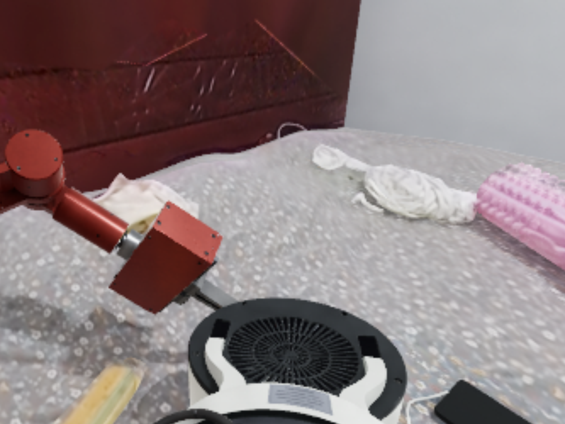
Can you tell how far the point at (491, 401) is from the camera?
Options: 35.0 inches | 12.3 inches | 20.7 inches
20.7 inches
Kindly provide the distance between the white crumpled cloth at (385, 178) and the point at (489, 412).
Options: 164.7 inches | 46.3 inches | 24.5 inches | 87.3 inches
24.5 inches
Check whether the white crumpled cloth at (385, 178) lies at a greater depth than the point at (17, 139).
Options: No | Yes
Yes
Give me the range from the camera to the point at (236, 397).
Options: 4.9 inches | 9.9 inches
9.9 inches
